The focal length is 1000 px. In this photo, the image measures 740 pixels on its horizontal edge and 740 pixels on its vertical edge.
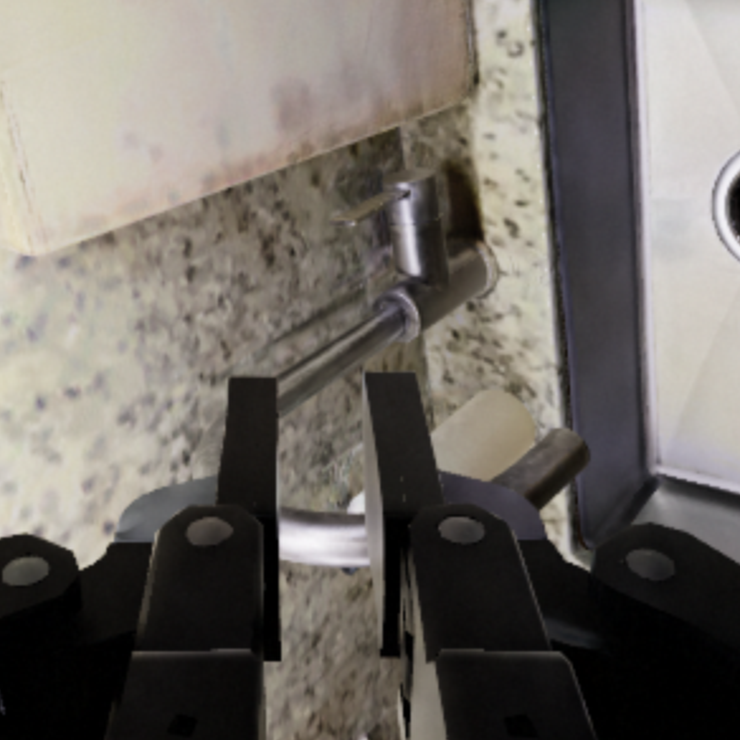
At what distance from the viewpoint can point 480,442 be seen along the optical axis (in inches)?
30.29

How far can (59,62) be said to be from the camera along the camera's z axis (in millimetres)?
473

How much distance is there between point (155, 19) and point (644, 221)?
0.494 meters

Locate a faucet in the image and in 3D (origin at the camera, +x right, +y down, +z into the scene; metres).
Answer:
(457,274), at (0.064, -0.072, 0.747)

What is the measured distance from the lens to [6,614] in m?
0.096

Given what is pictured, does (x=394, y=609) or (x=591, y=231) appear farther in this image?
(x=591, y=231)

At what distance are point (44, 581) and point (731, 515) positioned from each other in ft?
2.848

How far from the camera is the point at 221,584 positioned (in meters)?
0.101

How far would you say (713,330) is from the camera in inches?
34.39

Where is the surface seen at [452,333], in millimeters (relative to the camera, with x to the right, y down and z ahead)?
(66, -32, 832)

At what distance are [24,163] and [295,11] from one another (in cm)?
19.7

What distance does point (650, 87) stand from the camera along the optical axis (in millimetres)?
802

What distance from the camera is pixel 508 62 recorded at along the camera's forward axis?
0.696m

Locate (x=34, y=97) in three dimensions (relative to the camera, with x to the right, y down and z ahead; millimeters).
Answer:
(-164, -133, 468)

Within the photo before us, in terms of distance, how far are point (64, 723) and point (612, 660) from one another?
0.056m

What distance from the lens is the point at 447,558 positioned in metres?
0.106

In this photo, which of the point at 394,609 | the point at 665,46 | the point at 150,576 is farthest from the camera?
the point at 665,46
